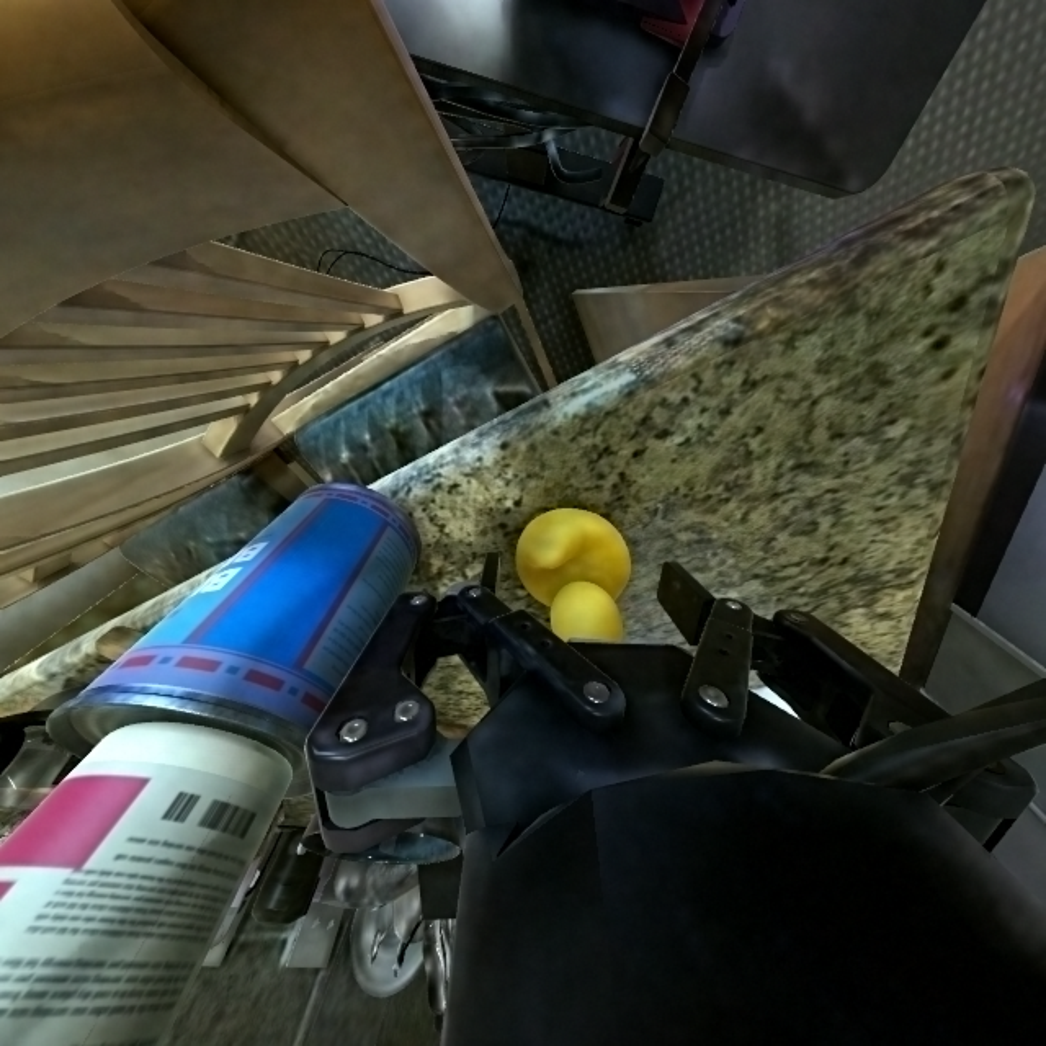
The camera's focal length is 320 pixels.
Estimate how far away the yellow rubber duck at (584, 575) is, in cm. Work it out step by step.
Real span ≈ 6.0 cm
Edges: (519, 575), (629, 575)
Apparent span = 629 - 519 = 110 px
Distance = focal length * real span / apparent span = 320 * 6.0 / 110 = 17.5 cm
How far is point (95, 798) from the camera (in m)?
0.072
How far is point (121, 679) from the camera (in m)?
0.084
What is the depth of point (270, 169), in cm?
7.5
